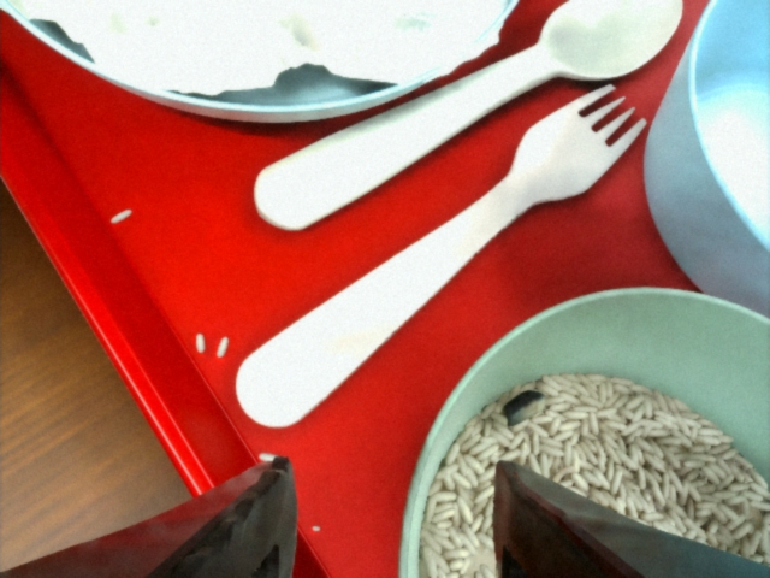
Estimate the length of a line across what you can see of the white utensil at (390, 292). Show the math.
Actual size ≈ 13.4 cm
Edges: (244, 411), (592, 130)
Apparent size = sqrt((592 - 244)^2 + (411 - 130)^2) = 447 px
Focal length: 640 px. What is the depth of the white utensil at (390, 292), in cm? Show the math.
Depth = focal length * actual size / apparent size = 640 * 13.4 / 447 = 19.2 cm
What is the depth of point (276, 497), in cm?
8.1
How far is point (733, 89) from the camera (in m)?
0.225
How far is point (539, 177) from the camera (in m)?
0.196
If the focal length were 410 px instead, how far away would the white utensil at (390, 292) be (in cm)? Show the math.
Depth = focal length * actual size / apparent size = 410 * 13.4 / 447 = 12.3 cm
